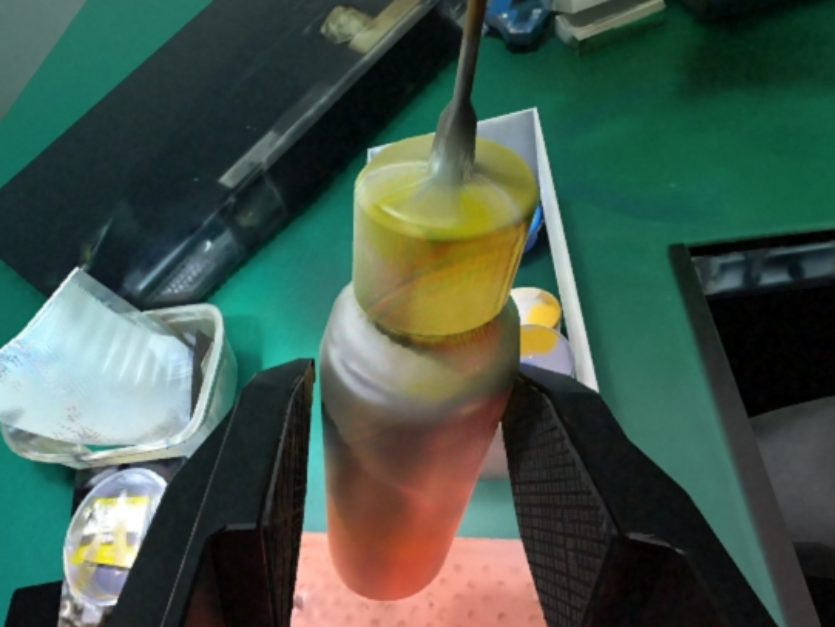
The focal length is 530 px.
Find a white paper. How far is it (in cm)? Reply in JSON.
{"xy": [90, 369], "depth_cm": 23.5}
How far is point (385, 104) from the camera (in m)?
0.378
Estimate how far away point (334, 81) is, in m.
0.359
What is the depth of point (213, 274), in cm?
33.6
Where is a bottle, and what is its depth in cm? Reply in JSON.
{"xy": [386, 366], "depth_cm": 7.6}
